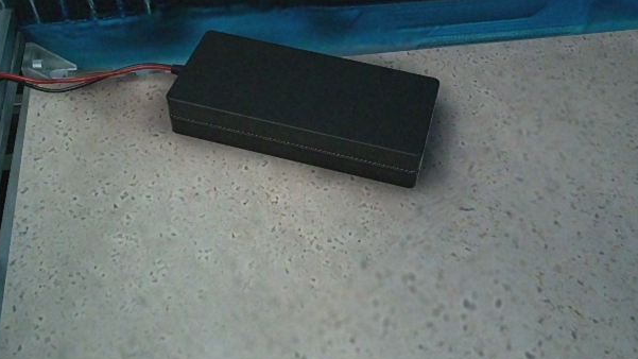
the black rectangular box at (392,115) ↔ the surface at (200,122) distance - 10.6 cm
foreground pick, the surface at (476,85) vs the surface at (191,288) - the surface at (191,288)
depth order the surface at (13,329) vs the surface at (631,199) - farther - the surface at (631,199)
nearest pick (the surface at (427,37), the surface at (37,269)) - the surface at (37,269)
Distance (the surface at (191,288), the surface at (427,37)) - 29.7 cm
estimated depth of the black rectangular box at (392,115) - 36.4 cm
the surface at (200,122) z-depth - 37.6 cm
